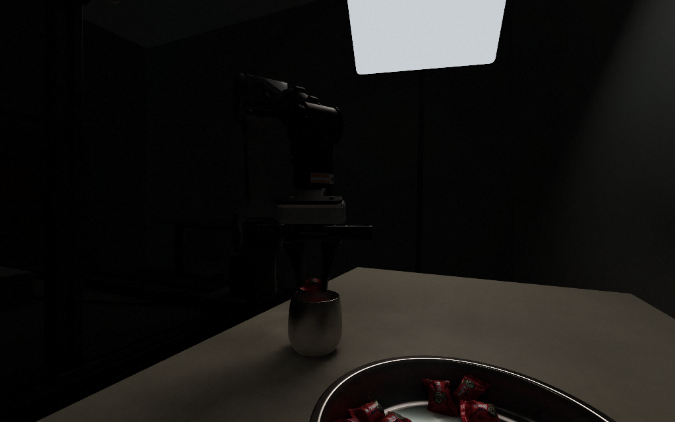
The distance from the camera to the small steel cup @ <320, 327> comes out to 16.1 in.
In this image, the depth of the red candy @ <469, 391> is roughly 12.2 in.
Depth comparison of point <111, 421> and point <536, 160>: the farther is point <536, 160>.
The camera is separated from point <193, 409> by 12.2 in.
